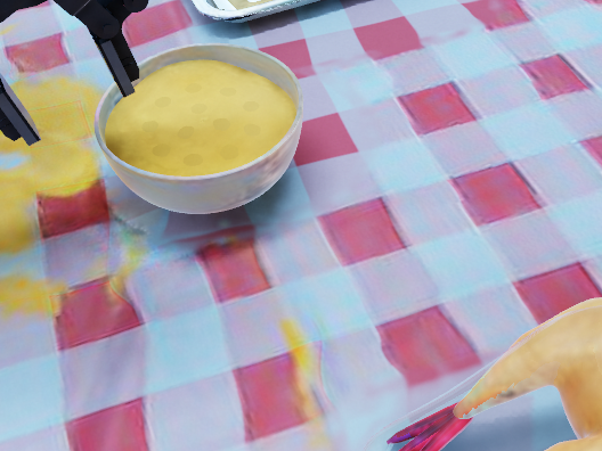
Query: Report the depth value at the surface at 415,244. In mm, please.
Result: Roughly 446 millimetres.
Query: Report the depth value at the surface at 538,310. In mm, please.
Result: Roughly 412 millimetres.
Query: Report the depth value at the beige bowl seen at 180,197. In mm, please.
Result: Roughly 423 millimetres.
Query: Report the depth value at the surface at 232,423. In mm, please.
Result: Roughly 381 millimetres.
